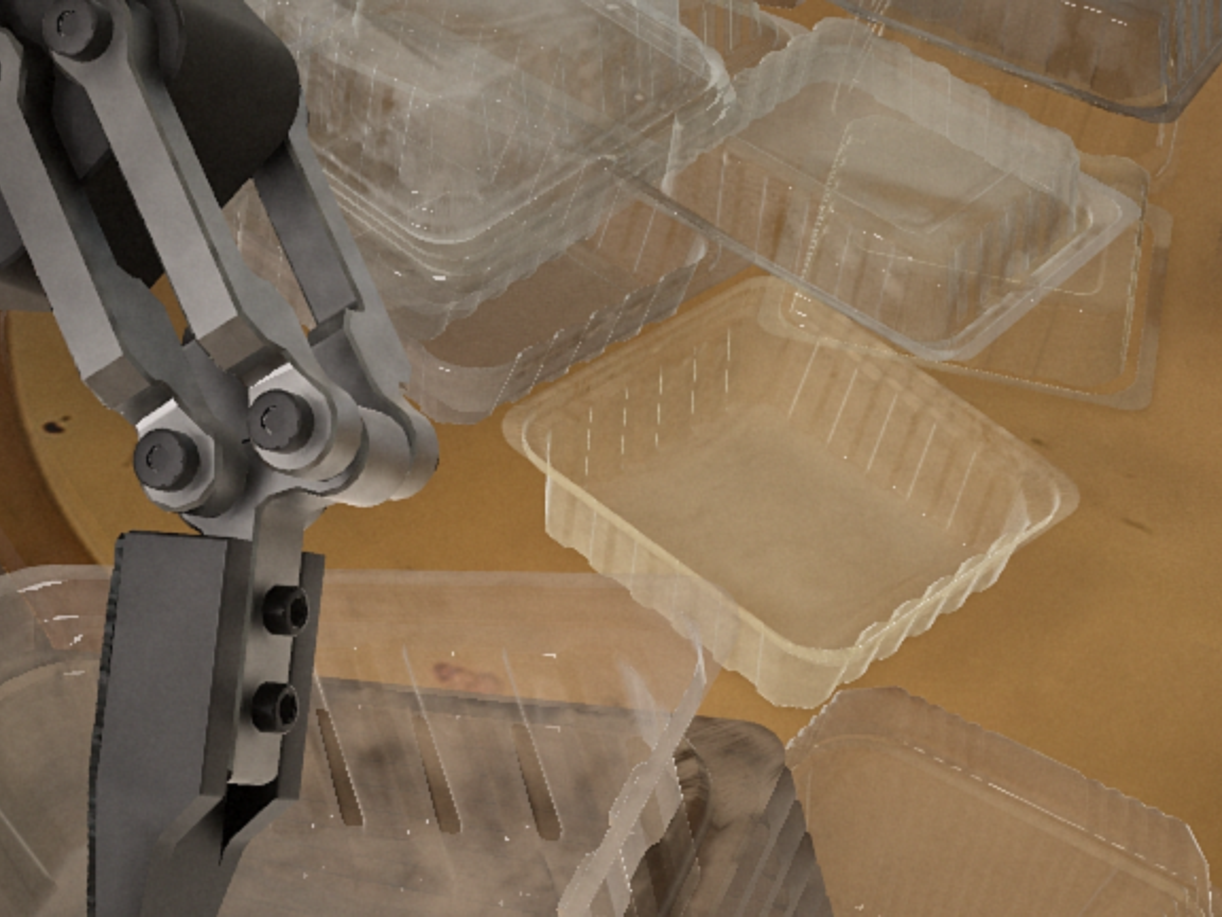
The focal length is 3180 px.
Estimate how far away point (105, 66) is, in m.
0.320
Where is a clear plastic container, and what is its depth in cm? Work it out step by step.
Position in the image: (754, 491)
Edges: (609, 354), (950, 611)
Apparent span = √((950 − 609)² + (611 − 354)²) = 427 px
True span ≈ 10.0 cm
Distance = focal length × true span / apparent span = 3180 × 10.0 / 427 = 74.5 cm
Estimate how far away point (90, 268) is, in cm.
31.8
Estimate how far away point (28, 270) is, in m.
0.332
